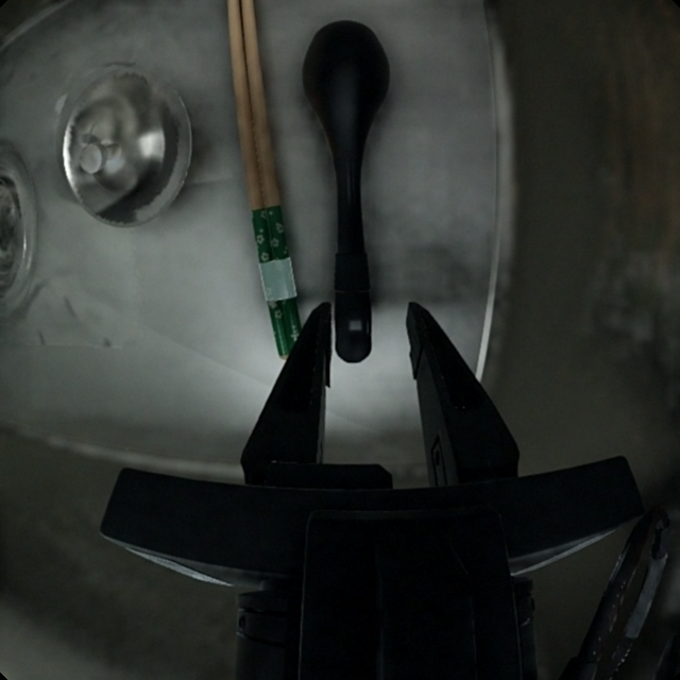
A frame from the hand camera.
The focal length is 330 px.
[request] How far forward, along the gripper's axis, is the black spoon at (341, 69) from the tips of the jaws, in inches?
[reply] 2.0 in.
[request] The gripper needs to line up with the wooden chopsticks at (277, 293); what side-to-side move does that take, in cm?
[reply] 4.0 cm to the left.
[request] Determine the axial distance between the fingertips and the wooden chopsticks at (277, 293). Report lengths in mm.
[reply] 30 mm.
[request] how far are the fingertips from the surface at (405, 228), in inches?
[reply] 2.2 in.
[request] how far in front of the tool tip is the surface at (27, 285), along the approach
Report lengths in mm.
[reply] 46 mm.
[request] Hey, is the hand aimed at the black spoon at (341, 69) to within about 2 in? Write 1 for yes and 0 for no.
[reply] 0
